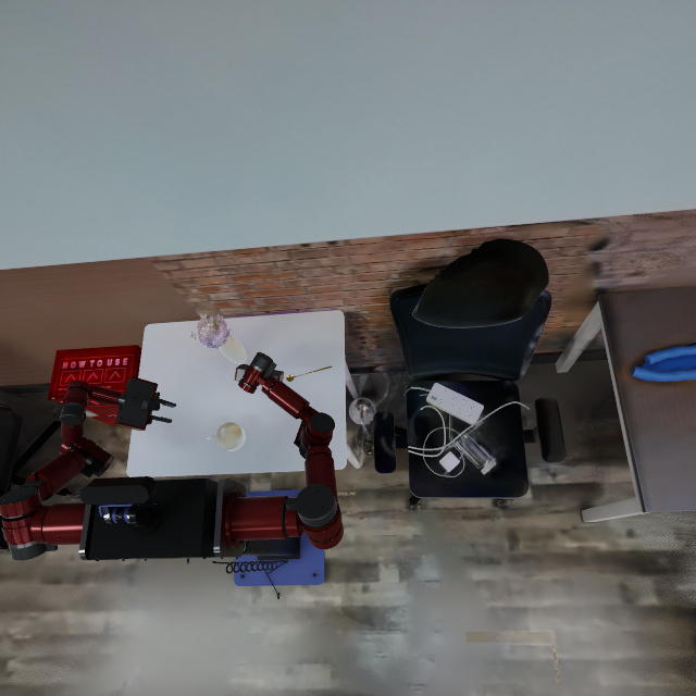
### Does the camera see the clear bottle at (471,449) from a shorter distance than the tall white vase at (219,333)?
No

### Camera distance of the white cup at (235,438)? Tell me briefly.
197 cm from the camera.

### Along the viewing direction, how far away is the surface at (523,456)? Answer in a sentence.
I'd estimate 213 cm.

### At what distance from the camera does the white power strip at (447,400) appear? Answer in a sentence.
It's about 221 cm away.

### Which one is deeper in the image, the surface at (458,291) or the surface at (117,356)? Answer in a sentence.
The surface at (117,356) is further.

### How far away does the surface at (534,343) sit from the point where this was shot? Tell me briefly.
Depth: 193 cm.

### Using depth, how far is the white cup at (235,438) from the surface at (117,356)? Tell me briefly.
approx 81 cm

